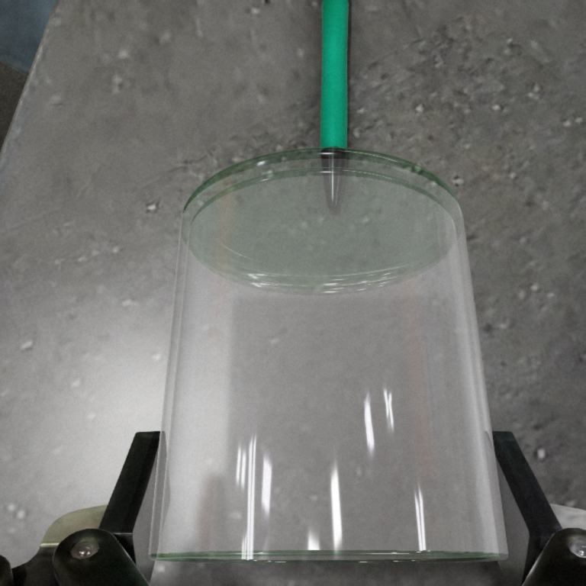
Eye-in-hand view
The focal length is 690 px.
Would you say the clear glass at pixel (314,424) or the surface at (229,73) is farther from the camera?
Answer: The surface at (229,73).
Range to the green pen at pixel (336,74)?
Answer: 26.2 cm.
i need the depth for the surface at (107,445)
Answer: 23.0 cm.
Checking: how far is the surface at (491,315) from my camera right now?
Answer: 24.6 cm.
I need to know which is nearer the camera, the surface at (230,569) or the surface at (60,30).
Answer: The surface at (230,569).
